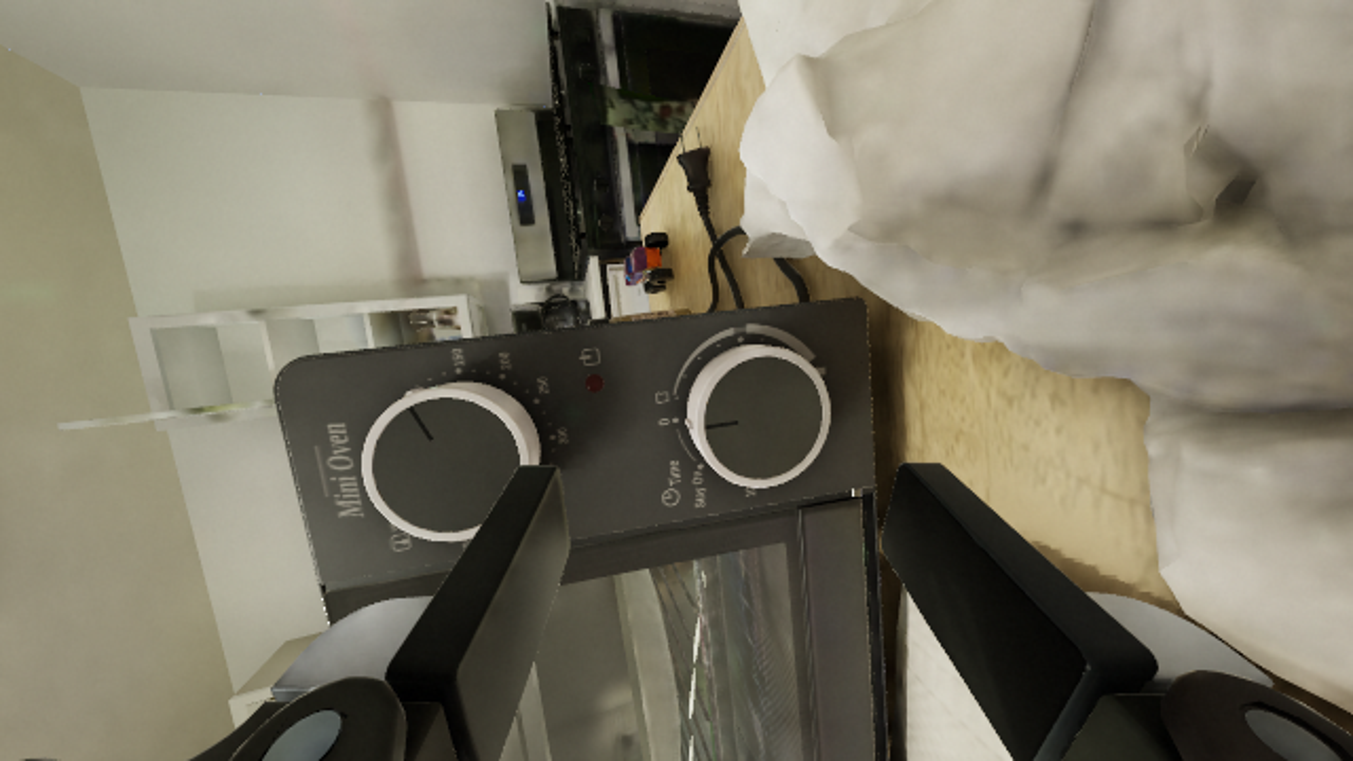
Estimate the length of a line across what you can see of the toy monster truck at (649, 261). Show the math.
Real size: about 6.7 cm
Edges: (649, 235), (649, 293)
Size in pixels = 293 - 235 = 58 px
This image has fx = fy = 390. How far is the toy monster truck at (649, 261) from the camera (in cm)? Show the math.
Distance = focal length * real size / size in pixels = 390 * 6.7 / 58 = 45.1 cm
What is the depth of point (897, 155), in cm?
8.2
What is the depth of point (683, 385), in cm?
12.9
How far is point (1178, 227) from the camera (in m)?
0.064
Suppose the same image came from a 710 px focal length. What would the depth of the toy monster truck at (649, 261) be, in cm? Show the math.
Distance = focal length * real size / size in pixels = 710 * 6.7 / 58 = 82.0 cm
